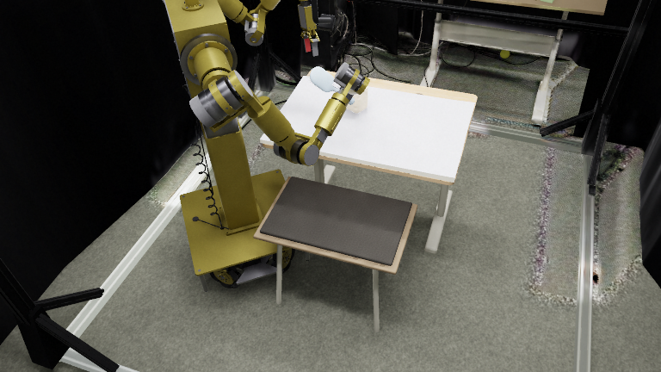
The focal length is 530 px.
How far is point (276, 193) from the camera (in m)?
2.517
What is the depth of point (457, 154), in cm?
206.2
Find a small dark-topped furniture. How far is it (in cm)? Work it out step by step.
Pixel: (343, 226)
Edge pixels: (258, 227), (397, 268)
Span in pixels = √((397 - 258)² + (268 - 227)²) = 145 px
Real span ≈ 57.5 cm
Depth = focal length × real span / span in pixels = 530 × 57.5 / 145 = 210.2 cm
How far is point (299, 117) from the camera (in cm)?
228.0
